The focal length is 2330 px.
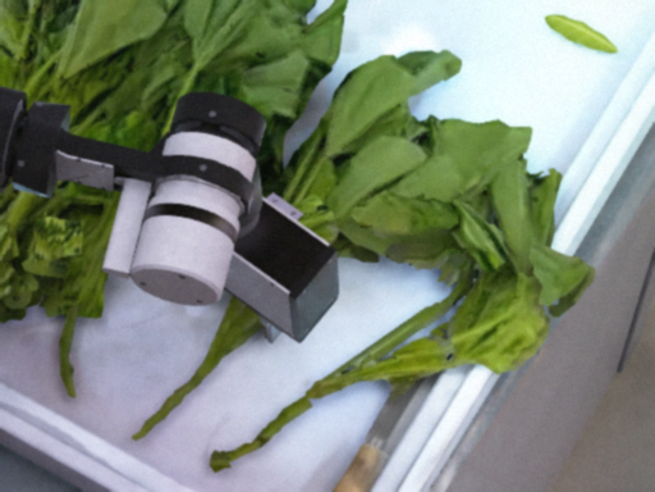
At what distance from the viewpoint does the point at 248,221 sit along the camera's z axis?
1491mm

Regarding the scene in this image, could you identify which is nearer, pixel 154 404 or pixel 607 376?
pixel 154 404

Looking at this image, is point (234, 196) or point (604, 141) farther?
point (604, 141)

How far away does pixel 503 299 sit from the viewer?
5.391 ft

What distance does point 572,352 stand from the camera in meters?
2.171

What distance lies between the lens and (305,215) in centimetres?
162.2

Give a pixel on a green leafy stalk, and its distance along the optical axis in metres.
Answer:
[363, 108], 1.703 metres

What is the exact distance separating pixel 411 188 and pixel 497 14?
0.194m

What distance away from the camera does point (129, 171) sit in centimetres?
137.1

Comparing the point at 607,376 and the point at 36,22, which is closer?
the point at 36,22

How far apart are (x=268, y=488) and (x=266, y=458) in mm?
23

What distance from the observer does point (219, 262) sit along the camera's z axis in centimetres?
135.4

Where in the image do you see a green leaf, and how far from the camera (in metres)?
[583, 31], 1.777 metres

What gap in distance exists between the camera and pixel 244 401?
1660 mm

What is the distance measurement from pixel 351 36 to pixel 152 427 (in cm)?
35.1

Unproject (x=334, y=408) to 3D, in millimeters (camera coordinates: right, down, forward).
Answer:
(5, 115, 1656)

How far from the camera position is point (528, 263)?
164.9 centimetres

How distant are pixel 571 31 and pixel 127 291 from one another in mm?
394

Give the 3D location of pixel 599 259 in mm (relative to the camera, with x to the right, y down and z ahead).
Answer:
(202, 10, 1737)
